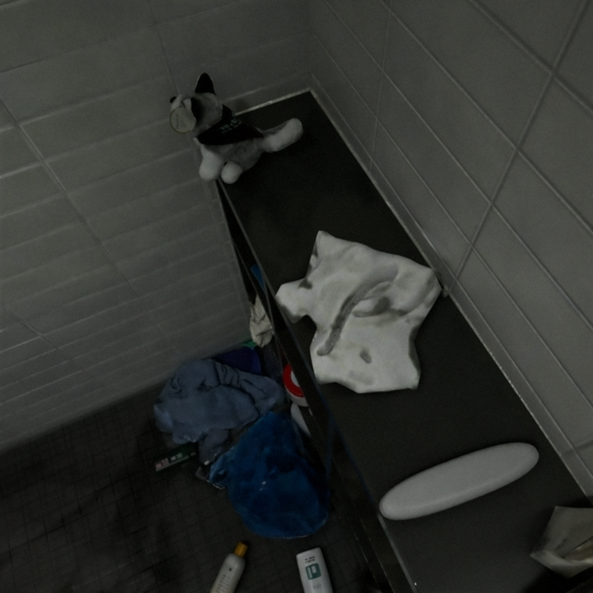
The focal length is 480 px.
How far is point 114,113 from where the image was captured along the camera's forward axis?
2.405ft

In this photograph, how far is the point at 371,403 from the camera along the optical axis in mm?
577

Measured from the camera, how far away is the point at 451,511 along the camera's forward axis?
51.7cm

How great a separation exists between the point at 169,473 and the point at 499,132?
1.32 m

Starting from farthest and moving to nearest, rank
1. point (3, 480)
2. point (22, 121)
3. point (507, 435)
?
1. point (3, 480)
2. point (22, 121)
3. point (507, 435)

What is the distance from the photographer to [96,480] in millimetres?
1423

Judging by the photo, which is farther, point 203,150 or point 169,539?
point 169,539

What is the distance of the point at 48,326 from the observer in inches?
42.72

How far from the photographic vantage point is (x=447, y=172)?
0.54m

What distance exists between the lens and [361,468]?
0.54 metres

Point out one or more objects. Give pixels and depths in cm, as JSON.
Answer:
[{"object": "small paper bag", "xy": [573, 528], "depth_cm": 46.1}, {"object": "shampoo bottle", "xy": [318, 571], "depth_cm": 125.4}, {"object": "white cloth", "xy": [373, 295], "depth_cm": 60.3}, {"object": "plush husky", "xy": [211, 116], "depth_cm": 68.1}, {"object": "pale blue shirt", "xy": [205, 401], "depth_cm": 139.2}, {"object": "blue plastic bag", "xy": [265, 498], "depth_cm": 115.4}]

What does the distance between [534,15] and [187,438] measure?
4.347 ft

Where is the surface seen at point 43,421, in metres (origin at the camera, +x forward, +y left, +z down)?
(1.442, 0.756, 0.373)

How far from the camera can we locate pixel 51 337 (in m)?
1.12

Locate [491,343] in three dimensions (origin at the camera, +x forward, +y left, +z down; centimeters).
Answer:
(58.9, -23.9, 5.8)

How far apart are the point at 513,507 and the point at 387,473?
0.14m

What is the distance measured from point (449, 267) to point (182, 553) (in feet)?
3.75
